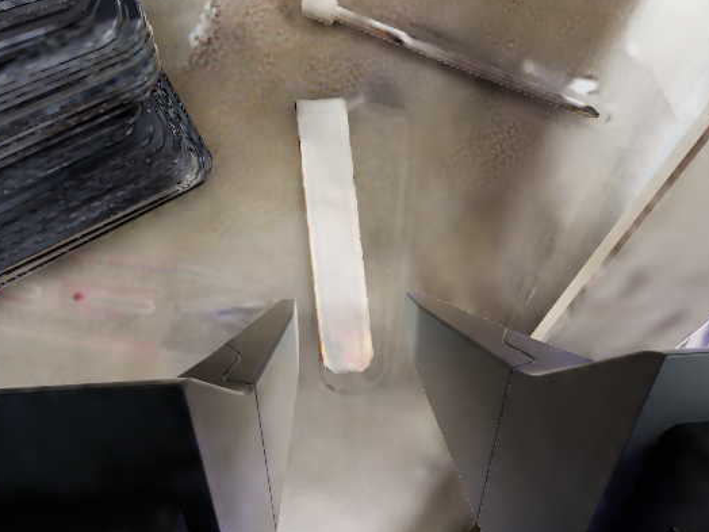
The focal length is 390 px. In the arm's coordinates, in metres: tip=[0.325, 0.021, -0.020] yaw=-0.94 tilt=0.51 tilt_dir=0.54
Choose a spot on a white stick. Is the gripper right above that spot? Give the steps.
White stick: at (336, 165)
Where the gripper would land: (341, 314)
Offset right in the picture ≈ 0.001 m
Offset up in the picture ≈ 0.052 m
Picture right, in the arm's axes = (cos(yaw), sin(yaw)) = (cos(-0.94), sin(-0.94)) = (0.590, -0.808)
Picture up, in the arm's axes = (-sin(yaw), cos(yaw)) = (0.808, 0.590)
Move = offset right × picture right + offset up × picture up = 0.001 × (0.590, -0.808) + 0.052 × (0.808, 0.590) = (0.043, 0.030) m
Target = tip + move = (0.325, 0.021) + (0.043, 0.030) = (0.368, 0.051) m
Length of the move = √(0.043² + 0.030²) = 0.052 m
Lined up (within 0.02 m)? 0.052 ≥ 0.02, so no
